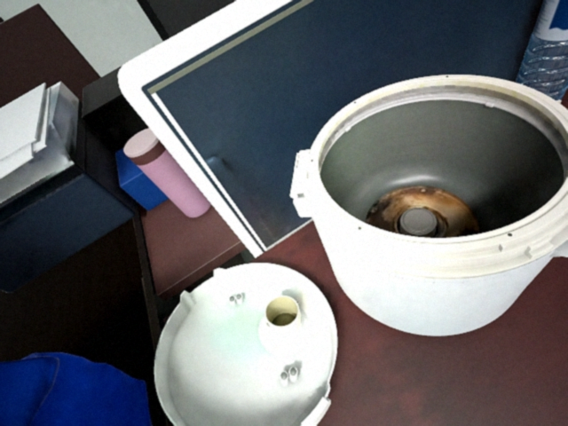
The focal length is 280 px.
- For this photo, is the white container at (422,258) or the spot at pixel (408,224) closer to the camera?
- the white container at (422,258)
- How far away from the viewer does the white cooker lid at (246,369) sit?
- 33.4 cm
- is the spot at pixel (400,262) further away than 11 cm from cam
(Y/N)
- Y
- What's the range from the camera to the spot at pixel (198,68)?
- 25.1 cm
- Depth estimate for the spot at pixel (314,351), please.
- 33.3 cm
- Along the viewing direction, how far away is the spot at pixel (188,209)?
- 52.4 cm
